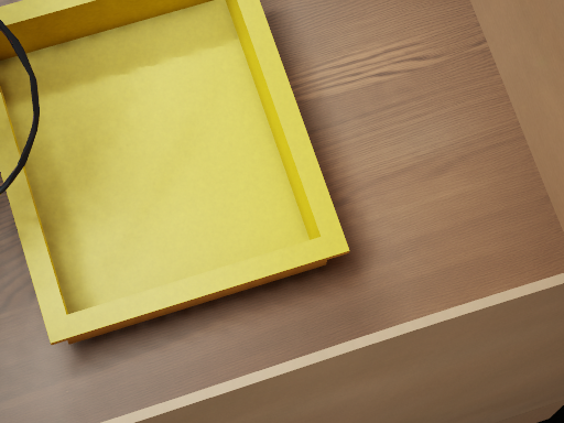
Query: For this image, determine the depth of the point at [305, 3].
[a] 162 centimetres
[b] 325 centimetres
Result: [a] 162 centimetres
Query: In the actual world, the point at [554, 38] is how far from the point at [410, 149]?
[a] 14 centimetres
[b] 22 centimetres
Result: [b] 22 centimetres
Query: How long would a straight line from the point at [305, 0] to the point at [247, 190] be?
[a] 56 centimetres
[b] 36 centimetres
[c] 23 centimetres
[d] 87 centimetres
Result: [c] 23 centimetres
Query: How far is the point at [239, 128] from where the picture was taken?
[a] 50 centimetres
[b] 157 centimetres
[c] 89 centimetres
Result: [b] 157 centimetres
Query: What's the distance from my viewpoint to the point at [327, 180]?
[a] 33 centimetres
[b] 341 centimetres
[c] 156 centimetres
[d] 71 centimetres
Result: [c] 156 centimetres
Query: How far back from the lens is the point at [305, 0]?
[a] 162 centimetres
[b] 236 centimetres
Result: [a] 162 centimetres
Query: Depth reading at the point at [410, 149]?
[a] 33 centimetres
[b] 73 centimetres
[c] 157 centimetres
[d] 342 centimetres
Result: [c] 157 centimetres
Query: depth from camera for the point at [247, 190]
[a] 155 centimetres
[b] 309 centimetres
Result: [a] 155 centimetres
